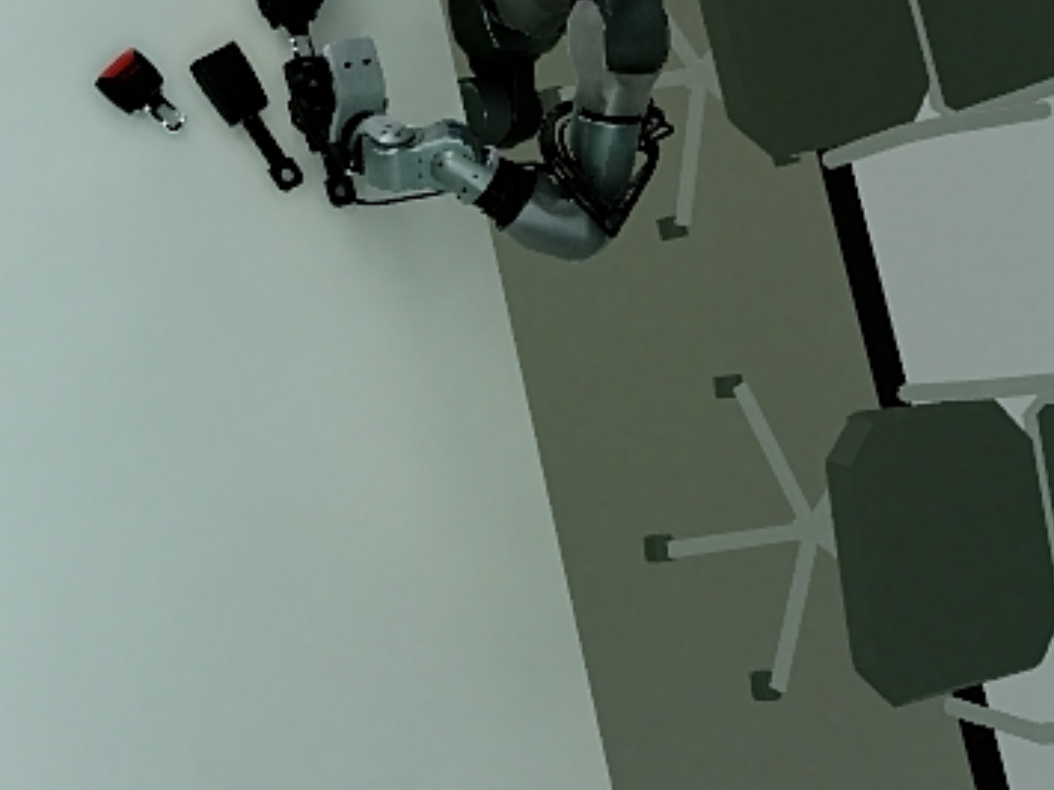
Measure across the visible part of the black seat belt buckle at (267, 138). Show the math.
True size ≈ 15.8 cm
Endpoints: (210, 53), (299, 186)
Apparent size = √((299 − 210)² + (186 − 53)²) = 160 px
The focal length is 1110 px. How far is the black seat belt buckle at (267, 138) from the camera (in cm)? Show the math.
Distance = focal length × true size ÷ apparent size = 1110 × 15.8 ÷ 160 = 109.6 cm
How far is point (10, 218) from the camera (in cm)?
101.9
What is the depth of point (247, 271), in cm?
110.5
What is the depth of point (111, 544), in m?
1.008
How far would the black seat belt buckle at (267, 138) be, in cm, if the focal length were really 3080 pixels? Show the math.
Distance = focal length × true size ÷ apparent size = 3080 × 15.8 ÷ 160 = 304.1 cm
